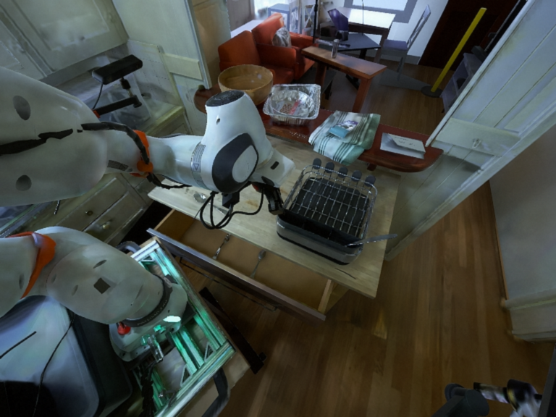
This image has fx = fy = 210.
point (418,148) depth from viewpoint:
935 mm
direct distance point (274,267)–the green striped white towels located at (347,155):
625 mm
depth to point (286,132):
1023 mm
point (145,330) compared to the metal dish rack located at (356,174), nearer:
Point (145,330)
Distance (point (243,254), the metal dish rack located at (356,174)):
656 mm
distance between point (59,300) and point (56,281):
33 mm
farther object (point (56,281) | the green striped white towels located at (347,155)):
The green striped white towels located at (347,155)
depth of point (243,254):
1054 mm
